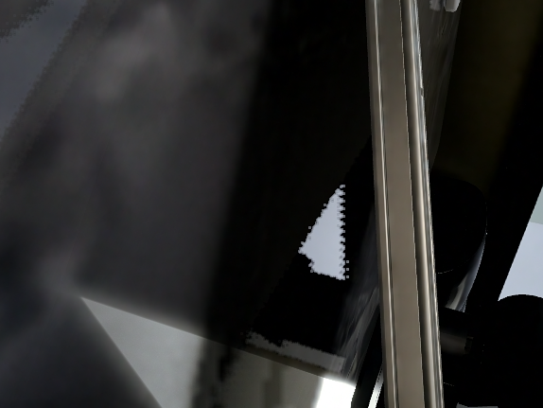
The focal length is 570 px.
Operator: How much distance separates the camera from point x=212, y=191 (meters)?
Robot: Approximately 0.116 meters.
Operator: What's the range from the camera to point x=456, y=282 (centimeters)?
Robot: I'd say 67.2 centimeters.
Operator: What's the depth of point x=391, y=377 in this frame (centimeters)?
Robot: 8.9 centimeters, roughly.
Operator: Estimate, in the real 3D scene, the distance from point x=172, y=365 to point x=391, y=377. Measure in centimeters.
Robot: Roughly 4.8 centimeters in a straight line.
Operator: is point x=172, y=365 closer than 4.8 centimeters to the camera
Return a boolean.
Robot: false
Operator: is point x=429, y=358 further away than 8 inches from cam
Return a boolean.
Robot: false
